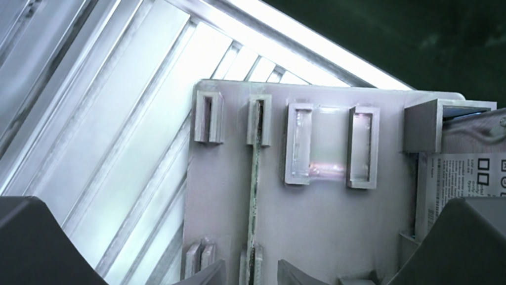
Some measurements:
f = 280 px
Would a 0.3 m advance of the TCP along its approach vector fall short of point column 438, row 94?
no

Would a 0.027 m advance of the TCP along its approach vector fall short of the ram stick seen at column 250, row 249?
yes

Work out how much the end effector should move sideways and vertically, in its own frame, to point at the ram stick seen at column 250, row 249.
Move 1 mm to the left and 44 mm down.

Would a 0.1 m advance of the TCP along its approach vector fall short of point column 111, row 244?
no

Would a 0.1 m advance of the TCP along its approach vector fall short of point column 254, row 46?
yes

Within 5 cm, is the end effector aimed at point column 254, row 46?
no

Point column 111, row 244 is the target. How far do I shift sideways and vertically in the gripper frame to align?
To center point column 111, row 244 on the tool axis, the gripper moves 112 mm to the left and 70 mm down.

